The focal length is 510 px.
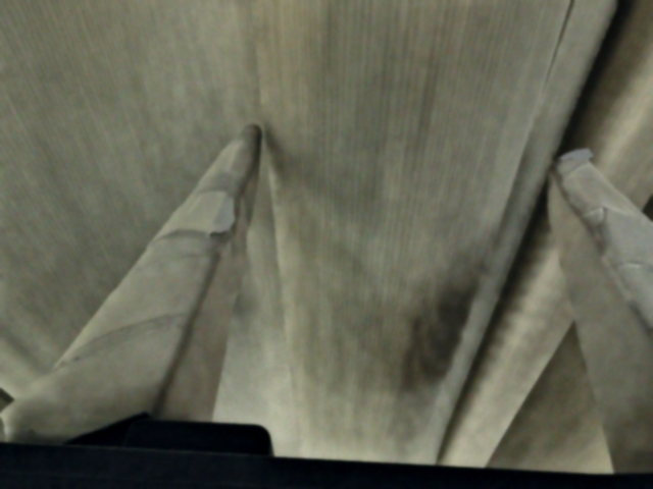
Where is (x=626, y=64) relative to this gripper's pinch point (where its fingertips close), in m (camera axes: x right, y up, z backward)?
(0.063, 0.022, -0.004)

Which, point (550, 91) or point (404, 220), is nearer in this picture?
point (404, 220)

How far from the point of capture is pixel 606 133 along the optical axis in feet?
0.488

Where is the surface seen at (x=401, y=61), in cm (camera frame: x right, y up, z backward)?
(1.2, 3.0, -8.5)

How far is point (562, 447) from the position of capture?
1.513 feet

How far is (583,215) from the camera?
0.100 metres

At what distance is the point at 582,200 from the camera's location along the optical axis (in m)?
0.103

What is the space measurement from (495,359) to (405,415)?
0.271 feet

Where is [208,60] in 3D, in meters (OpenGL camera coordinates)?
(-0.051, 0.080, -0.222)

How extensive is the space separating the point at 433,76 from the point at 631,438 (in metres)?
0.066

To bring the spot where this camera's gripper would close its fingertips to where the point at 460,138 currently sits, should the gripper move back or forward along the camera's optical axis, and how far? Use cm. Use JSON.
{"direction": "back", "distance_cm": 3.8}

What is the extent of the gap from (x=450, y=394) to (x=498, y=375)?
0.049 metres

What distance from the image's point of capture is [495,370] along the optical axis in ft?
0.842

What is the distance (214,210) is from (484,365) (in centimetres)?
20.5

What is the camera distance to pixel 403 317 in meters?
0.139

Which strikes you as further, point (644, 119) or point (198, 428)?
point (644, 119)

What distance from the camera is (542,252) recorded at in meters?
0.192

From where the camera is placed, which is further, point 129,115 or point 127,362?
point 129,115

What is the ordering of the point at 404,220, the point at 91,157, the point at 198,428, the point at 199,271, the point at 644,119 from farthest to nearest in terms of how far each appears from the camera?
the point at 91,157 > the point at 644,119 > the point at 404,220 > the point at 199,271 > the point at 198,428

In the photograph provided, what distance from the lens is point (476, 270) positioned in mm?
134

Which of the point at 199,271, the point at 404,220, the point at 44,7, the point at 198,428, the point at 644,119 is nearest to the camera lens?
the point at 198,428

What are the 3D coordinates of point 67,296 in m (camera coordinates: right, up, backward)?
(-0.125, -0.025, -0.248)

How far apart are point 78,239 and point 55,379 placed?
0.182 metres

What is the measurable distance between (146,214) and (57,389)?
0.196 meters

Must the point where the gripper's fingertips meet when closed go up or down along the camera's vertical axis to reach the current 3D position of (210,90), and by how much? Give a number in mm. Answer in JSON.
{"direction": "up", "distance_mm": 44}

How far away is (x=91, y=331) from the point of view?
0.246 ft

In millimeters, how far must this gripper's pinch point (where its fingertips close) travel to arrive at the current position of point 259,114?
124
